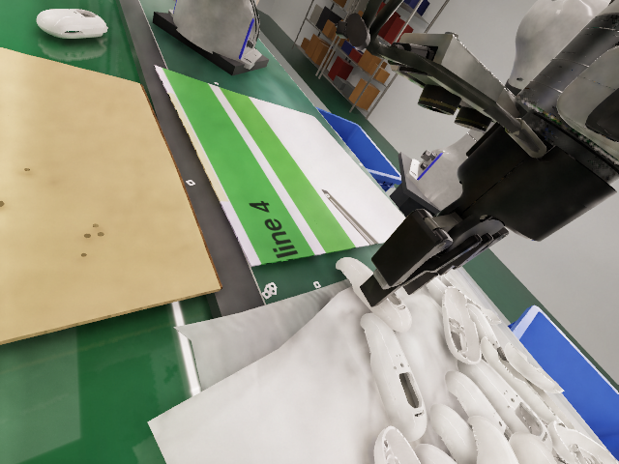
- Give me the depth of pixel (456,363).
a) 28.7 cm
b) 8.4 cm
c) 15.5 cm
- a) 28.7 cm
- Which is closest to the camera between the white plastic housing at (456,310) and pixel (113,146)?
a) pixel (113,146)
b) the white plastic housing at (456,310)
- a) pixel (113,146)
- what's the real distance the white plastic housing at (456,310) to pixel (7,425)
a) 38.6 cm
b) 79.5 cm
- a) 38.6 cm
